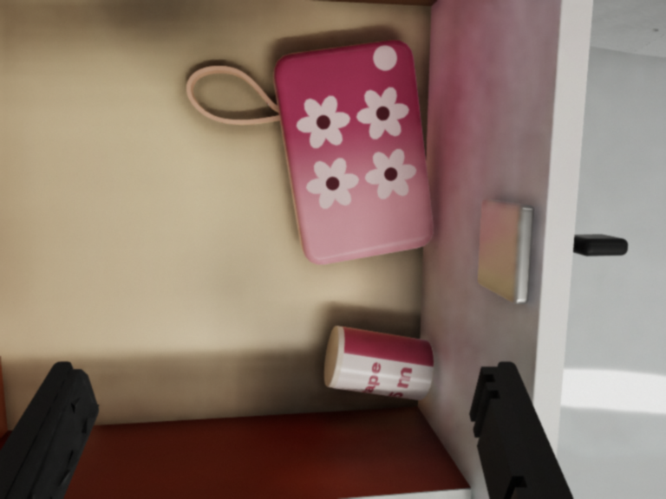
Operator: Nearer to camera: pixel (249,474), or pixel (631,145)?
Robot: Pixel (249,474).
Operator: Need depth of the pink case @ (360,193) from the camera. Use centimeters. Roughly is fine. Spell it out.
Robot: Thirty-three centimetres.
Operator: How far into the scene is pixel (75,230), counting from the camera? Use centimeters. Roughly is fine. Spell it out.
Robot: Thirty-four centimetres.
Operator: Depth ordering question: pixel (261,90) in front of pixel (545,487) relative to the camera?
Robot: No.
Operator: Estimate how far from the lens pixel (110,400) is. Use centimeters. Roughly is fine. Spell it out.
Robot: Thirty-six centimetres.
